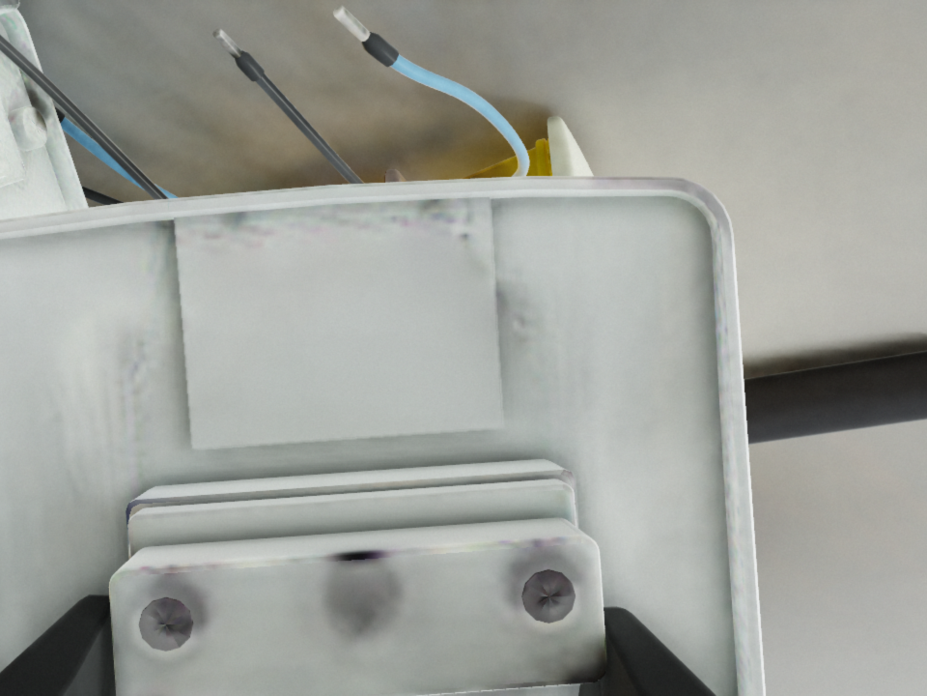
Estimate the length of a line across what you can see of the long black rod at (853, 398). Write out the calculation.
True size ≈ 2.8 cm
Edges: (849, 362), (858, 429)
Size in the image = √((858 - 849)² + (429 - 362)²) = 68 px
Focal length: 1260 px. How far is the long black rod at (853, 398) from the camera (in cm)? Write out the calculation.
Distance = focal length × true size / size in the image = 1260 × 2.8 / 68 = 51.9 cm
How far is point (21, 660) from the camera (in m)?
0.094
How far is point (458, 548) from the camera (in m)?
0.103
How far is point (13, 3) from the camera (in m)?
0.300
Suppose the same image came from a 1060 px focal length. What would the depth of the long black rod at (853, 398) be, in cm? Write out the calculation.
Distance = focal length × true size / size in the image = 1060 × 2.8 / 68 = 43.6 cm
